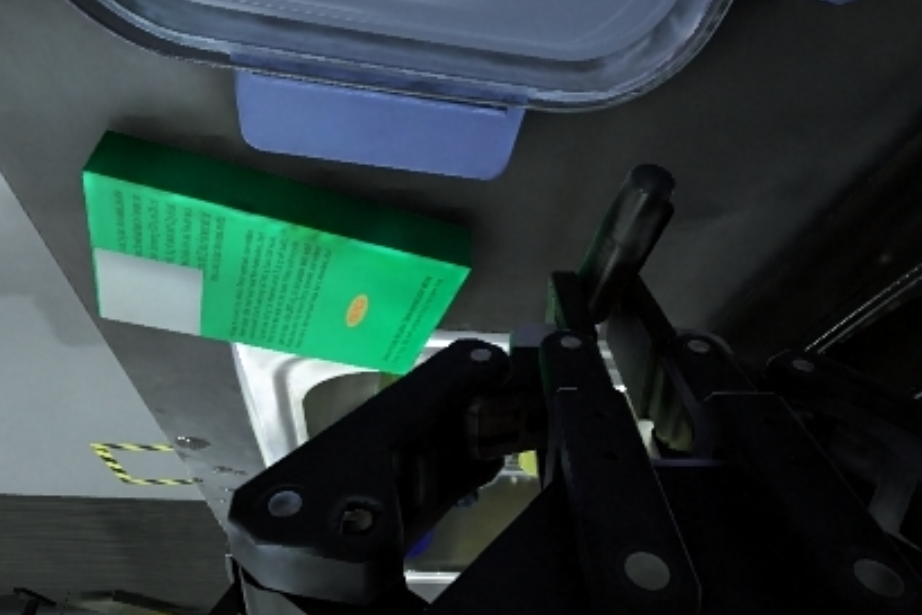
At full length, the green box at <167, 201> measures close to 0.127 m.
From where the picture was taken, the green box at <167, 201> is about 0.192 m away.
